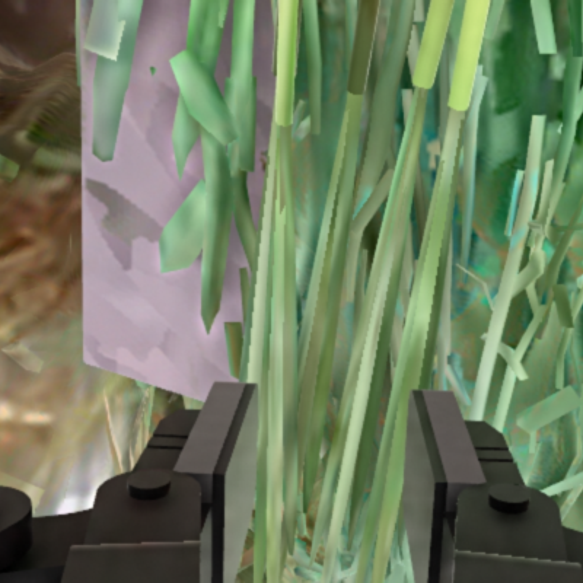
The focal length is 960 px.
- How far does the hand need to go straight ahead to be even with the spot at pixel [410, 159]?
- 125 millimetres.
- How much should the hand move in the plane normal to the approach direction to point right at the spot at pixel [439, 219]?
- 28 millimetres to the right; 16 millimetres up.
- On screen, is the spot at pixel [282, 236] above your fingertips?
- Yes.
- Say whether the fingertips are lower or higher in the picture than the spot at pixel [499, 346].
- Lower.
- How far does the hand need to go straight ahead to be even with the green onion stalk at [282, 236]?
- 137 millimetres.
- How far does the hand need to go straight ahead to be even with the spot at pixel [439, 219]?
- 124 millimetres.
